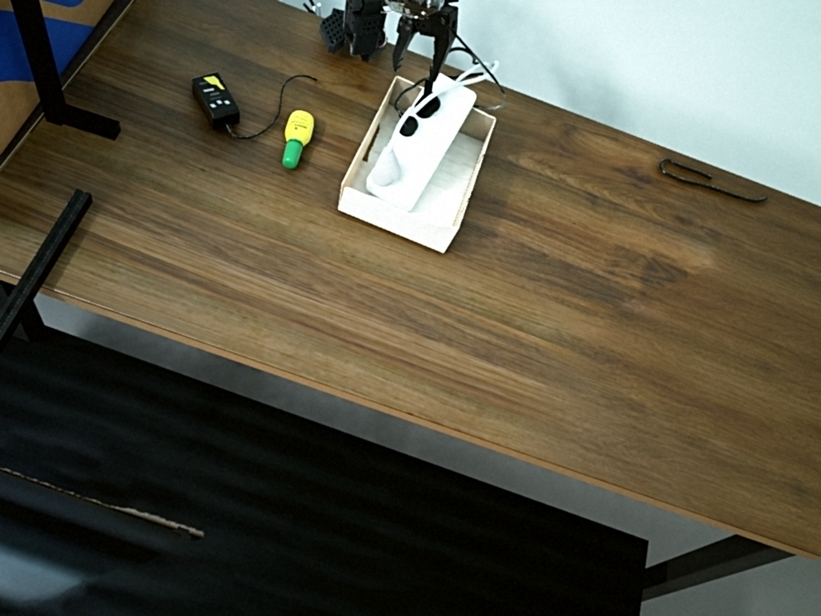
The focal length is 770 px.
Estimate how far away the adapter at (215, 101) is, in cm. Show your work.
Real size ≈ 9.2 cm
Endpoints: (201, 75), (231, 128)
Size in the image = √((231 - 201)² + (128 - 75)²) = 61 px
Depth = focal length × real size / size in the image = 770 × 9.2 / 61 = 116.1 cm
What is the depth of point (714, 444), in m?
1.060
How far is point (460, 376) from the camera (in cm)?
102.8
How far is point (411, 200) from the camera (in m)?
1.106
